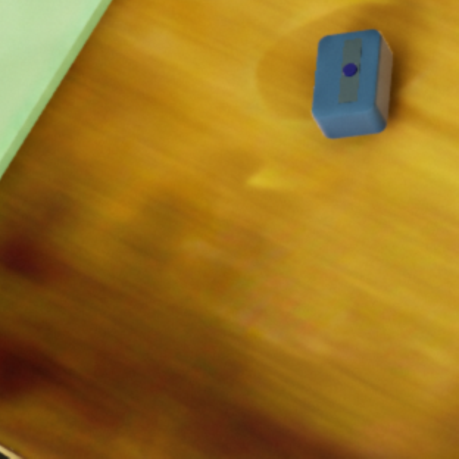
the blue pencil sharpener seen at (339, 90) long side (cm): 3
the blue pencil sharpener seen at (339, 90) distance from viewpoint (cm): 108
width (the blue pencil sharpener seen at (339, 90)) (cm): 2
